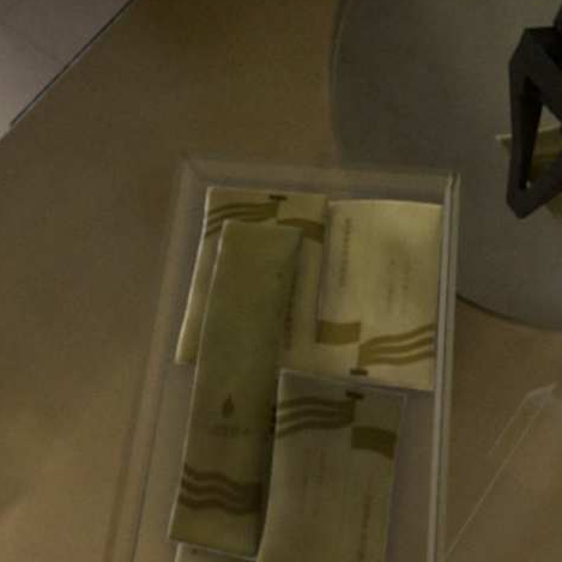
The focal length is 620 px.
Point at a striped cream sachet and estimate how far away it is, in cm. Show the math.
Position in the image: (390, 319)
Endpoints: (372, 383), (385, 200)
Apparent size = sqrt((385 - 372)^2 + (383 - 200)^2) = 183 px
Real size ≈ 10.2 cm
Distance from the camera = focal length * real size / apparent size = 620 * 10.2 / 183 = 34.6 cm
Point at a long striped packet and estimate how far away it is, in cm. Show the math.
Position in the image: (236, 313)
Endpoints: (211, 551), (267, 224)
Apparent size = sqrt((267 - 211)^2 + (551 - 224)^2) = 332 px
Real size ≈ 16.4 cm
Distance from the camera = focal length * real size / apparent size = 620 * 16.4 / 332 = 30.6 cm
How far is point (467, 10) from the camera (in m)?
0.523
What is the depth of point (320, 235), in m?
0.347
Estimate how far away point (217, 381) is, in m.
0.311
